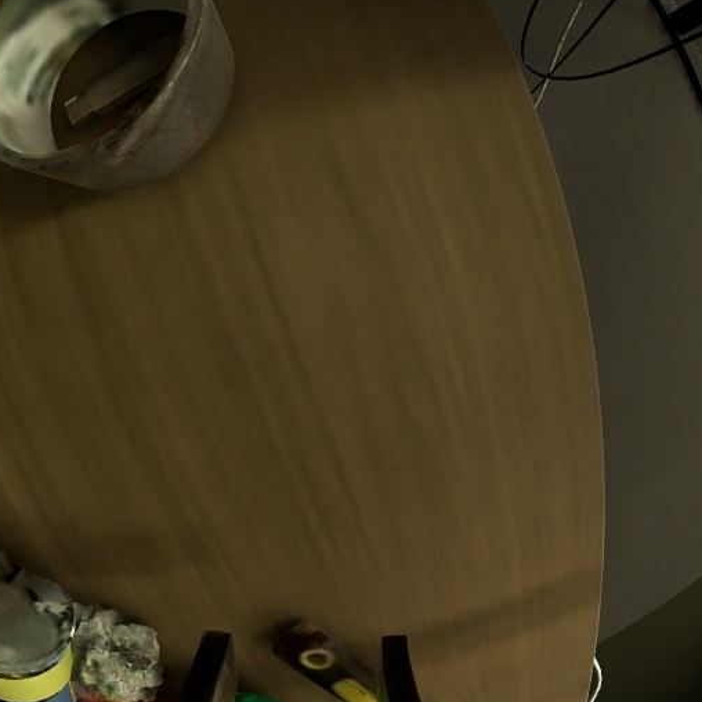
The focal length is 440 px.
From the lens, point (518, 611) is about 19.5 centimetres away.
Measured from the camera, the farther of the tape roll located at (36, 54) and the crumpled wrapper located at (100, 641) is the crumpled wrapper.
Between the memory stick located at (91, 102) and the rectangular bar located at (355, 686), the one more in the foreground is the memory stick.
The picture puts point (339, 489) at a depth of 17.2 centimetres.
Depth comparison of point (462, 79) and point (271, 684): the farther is point (271, 684).
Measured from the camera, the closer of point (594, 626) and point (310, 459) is point (310, 459).
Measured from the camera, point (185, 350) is 15.7 centimetres away.
